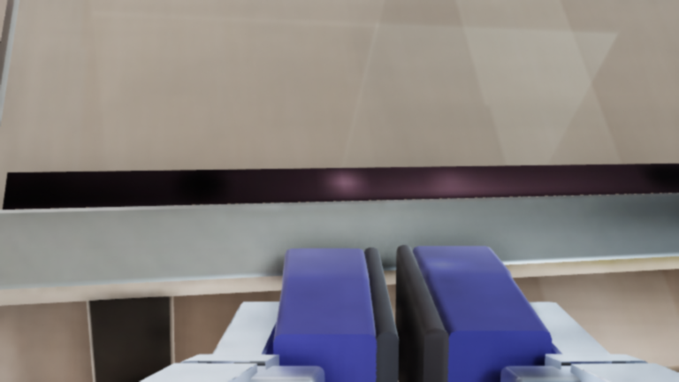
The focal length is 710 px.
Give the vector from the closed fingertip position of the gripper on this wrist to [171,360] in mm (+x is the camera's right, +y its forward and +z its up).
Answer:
(-32, 3, -9)

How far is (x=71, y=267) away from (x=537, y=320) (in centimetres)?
6.1

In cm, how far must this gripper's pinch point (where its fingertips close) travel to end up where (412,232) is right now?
1.3

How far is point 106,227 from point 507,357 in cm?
6.0

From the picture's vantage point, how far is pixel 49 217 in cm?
9.9

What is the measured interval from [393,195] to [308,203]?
0.014 meters

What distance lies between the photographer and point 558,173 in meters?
0.123

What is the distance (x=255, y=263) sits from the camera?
0.330ft

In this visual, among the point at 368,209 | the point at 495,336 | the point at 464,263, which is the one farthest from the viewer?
the point at 368,209

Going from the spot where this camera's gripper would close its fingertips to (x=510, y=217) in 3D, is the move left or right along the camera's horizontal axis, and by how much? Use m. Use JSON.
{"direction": "right", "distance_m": 0.021}

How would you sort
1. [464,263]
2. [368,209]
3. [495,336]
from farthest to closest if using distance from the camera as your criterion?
[368,209] > [464,263] > [495,336]

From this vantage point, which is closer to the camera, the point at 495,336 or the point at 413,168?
the point at 495,336

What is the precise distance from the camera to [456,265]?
8.6 centimetres

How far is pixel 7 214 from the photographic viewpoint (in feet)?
0.322

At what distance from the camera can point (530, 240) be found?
0.367 feet

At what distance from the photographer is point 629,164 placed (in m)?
0.127

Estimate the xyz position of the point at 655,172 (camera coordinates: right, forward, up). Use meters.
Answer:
(0.057, 0.127, 0.003)

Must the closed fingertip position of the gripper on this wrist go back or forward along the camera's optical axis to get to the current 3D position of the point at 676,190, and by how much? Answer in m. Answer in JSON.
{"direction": "forward", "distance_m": 0.023}

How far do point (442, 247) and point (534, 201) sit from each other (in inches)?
1.05

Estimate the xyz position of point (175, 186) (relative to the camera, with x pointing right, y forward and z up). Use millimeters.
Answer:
(-25, 107, 1)

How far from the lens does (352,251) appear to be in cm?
9.7

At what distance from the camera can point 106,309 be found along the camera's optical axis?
99 mm

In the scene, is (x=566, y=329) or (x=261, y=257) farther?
(x=261, y=257)

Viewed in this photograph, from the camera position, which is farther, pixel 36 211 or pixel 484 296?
pixel 36 211

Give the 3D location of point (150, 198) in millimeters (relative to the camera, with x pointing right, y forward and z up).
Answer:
(-28, 105, -1)

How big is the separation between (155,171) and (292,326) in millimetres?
49
